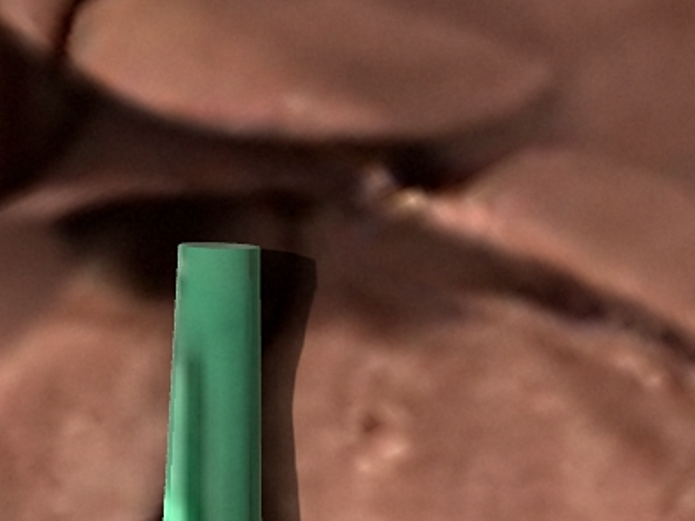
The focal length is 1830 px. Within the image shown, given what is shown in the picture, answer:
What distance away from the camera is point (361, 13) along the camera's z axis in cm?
25.1

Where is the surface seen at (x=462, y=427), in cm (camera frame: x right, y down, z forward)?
(1.6, 2.4, 25.7)

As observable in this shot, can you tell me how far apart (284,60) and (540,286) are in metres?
0.048

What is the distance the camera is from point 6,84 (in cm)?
25.7

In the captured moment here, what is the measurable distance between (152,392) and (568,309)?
6.0 cm

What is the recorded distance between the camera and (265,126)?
0.254 metres

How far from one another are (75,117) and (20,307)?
0.027 meters

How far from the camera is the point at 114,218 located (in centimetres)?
25.8

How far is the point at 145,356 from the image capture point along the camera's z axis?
254 millimetres

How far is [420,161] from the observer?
0.257 m

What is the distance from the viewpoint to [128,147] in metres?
0.257

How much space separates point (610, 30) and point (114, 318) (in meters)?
0.079

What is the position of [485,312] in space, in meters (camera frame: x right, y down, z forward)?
(0.019, 0.007, 0.258)

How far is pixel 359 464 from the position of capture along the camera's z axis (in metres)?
0.256
